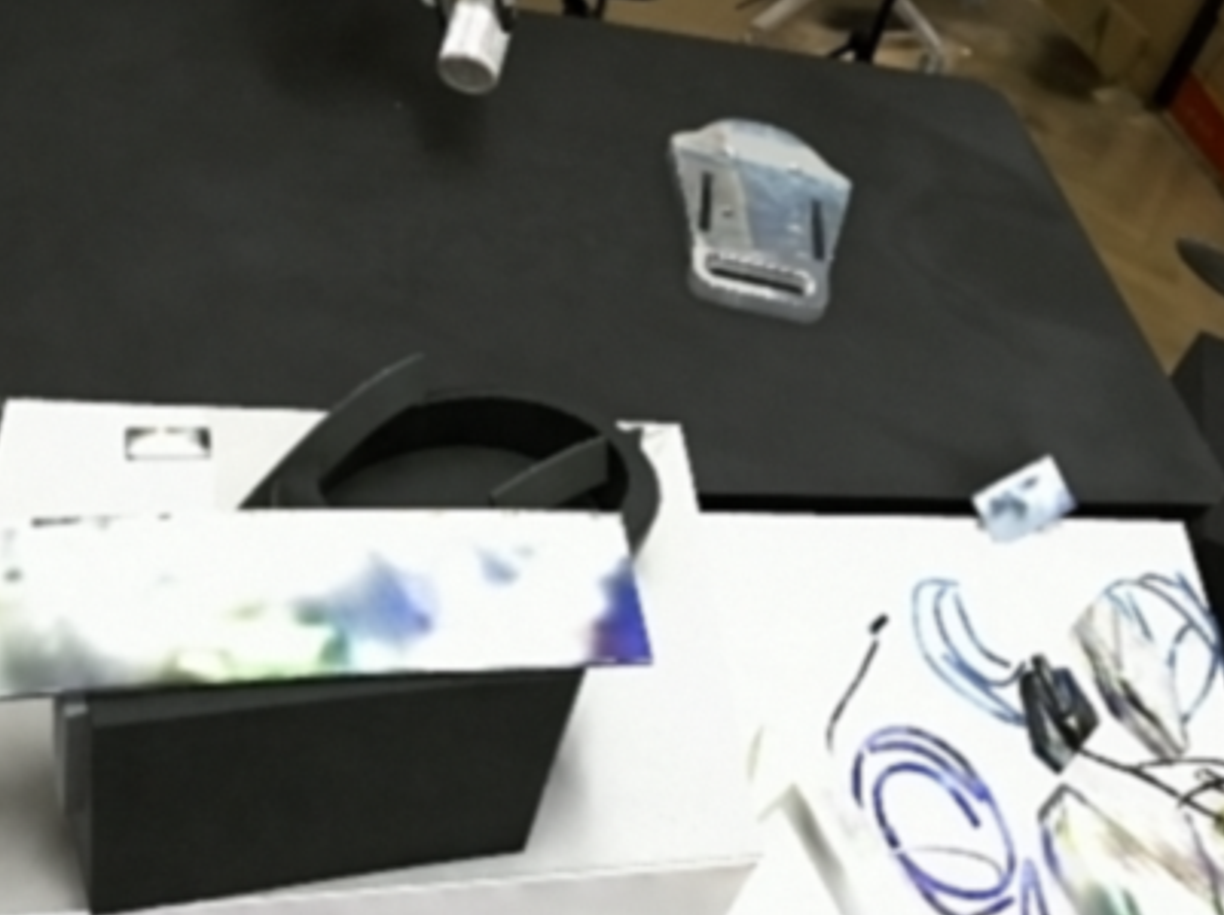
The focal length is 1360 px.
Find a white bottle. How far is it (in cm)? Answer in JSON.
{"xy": [465, 50], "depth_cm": 113.4}
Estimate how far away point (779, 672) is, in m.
0.98
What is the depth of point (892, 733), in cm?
97.3
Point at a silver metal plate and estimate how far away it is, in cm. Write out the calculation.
Position in the image: (737, 154)
Edge pixels: (678, 201), (838, 234)
Size in the image = √((838 - 678)² + (234 - 201)²) = 163 px
True size ≈ 15.9 cm
Distance from the camera = focal length · true size / size in the image = 1360 · 15.9 / 163 = 132.7 cm
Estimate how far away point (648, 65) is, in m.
1.48
